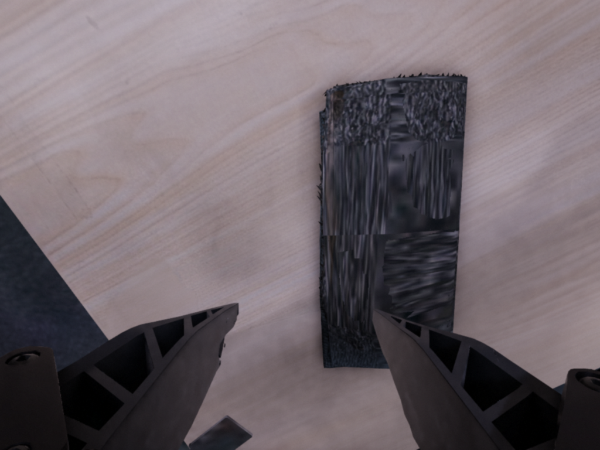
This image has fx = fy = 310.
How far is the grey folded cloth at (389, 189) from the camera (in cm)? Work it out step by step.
Physical span ~ 15.2 cm
Endpoints: (382, 368), (394, 76)
Span in pixels = sqrt((394 - 382)**2 + (368 - 76)**2) = 292 px
Distance from the camera = focal length * physical span / span in pixels = 310 * 15.2 / 292 = 16.1 cm
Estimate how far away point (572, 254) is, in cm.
17.6
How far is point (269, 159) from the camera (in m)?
0.160
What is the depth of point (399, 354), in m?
0.085
